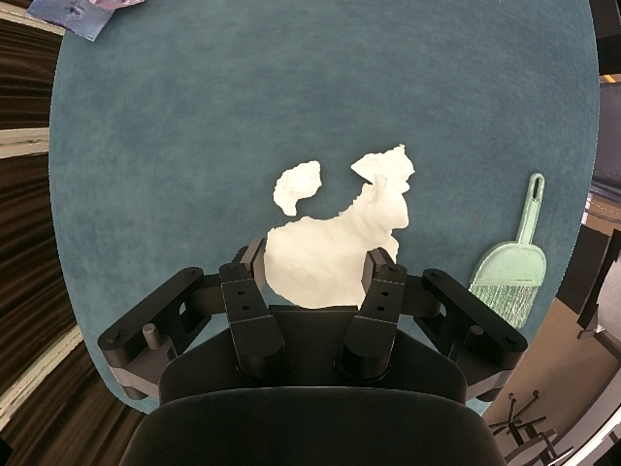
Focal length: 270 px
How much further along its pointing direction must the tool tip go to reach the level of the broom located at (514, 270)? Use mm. 68 millimeters.
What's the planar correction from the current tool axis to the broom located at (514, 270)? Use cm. Right: 22.6 centimeters, then down: 5.3 centimeters.
